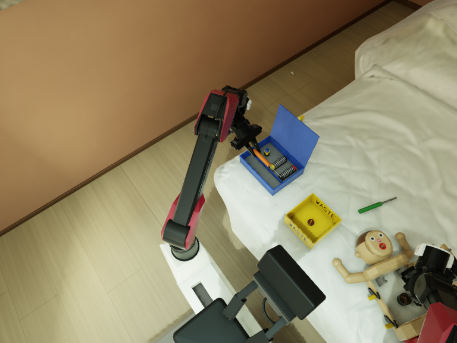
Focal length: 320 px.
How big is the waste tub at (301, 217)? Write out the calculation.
Physical span ≈ 13.3 cm
Opposite edges: (297, 204), (327, 235)
Span in pixels = √((327 - 297)² + (235 - 204)²) = 43 px
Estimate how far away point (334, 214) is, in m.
1.045
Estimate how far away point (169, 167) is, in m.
1.955
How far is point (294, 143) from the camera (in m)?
1.154
